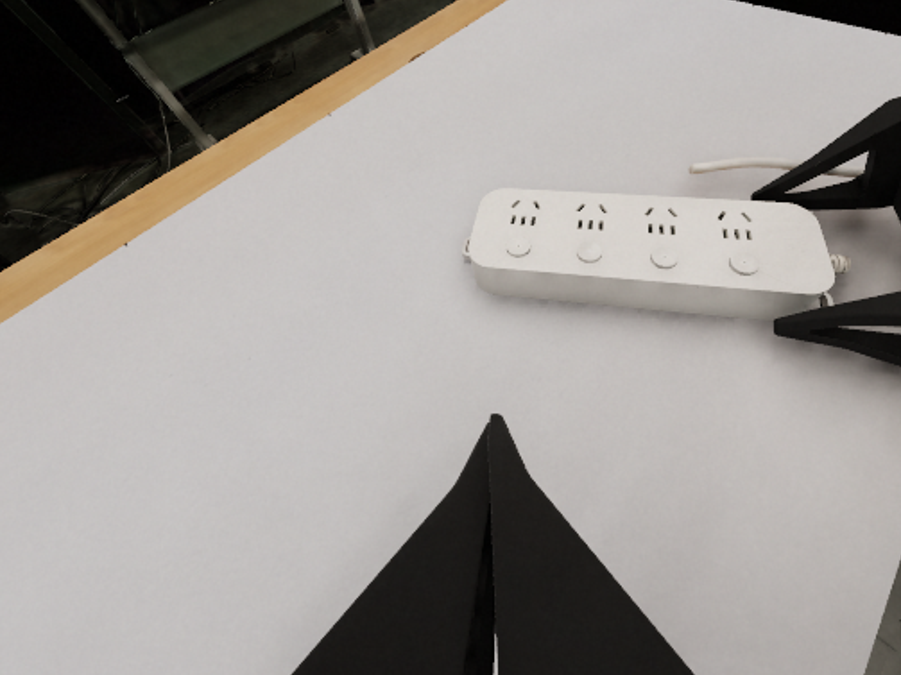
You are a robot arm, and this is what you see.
hand-cam up/down offset from the gripper axis to the white power strip seen at (677,264): Up 0.3 inches.
hand-cam up/down offset from the gripper axis to the surface at (40,534): Down 4.5 inches.
hand-cam up/down offset from the gripper axis to the surface at (762,532): Down 3.4 inches.
TCP to the white power strip seen at (677,264) along tool axis: 4.7 inches.
forward gripper travel left to the surface at (762,532): 1.0 inches.
the white power strip seen at (677,264) lateral side vs the fingertips: Right.
the surface at (40,534) depth from viewpoint: 7.9 inches.
